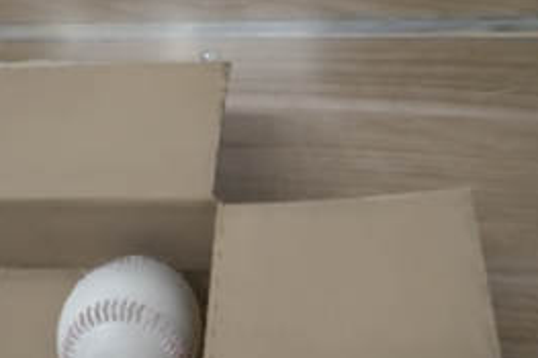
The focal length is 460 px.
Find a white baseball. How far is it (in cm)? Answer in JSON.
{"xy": [123, 326], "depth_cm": 20.9}
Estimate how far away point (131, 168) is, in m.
0.233
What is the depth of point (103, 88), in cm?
27.7
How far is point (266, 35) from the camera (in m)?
0.408
